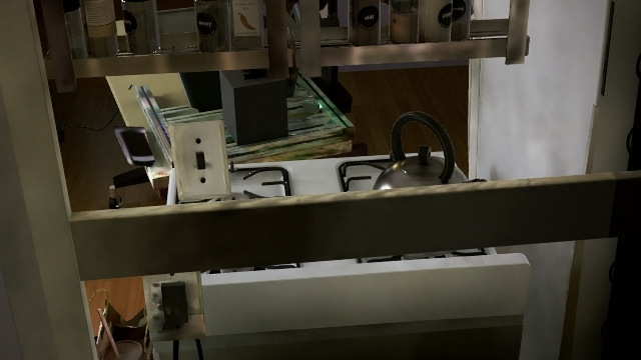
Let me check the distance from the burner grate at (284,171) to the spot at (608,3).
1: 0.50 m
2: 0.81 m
2

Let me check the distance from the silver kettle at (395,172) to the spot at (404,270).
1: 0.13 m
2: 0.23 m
2

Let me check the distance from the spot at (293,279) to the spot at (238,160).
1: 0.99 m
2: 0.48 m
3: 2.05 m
1

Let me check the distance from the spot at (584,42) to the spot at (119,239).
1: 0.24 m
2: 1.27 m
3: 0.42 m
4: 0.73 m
4

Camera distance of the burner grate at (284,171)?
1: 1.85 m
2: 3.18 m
1

